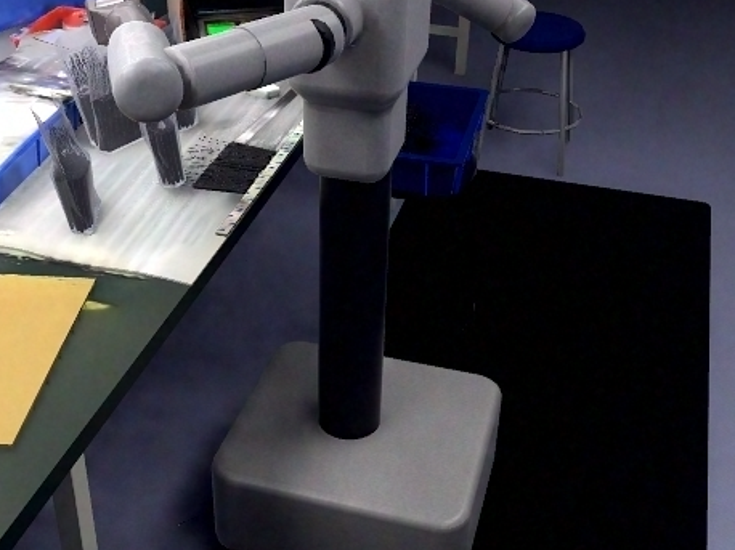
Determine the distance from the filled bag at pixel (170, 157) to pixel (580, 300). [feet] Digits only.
5.0

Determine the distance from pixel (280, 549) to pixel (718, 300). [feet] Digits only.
5.3

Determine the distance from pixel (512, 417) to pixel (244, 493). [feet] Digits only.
2.7

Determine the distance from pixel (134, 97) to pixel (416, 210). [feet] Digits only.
7.3

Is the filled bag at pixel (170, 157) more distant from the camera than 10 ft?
no

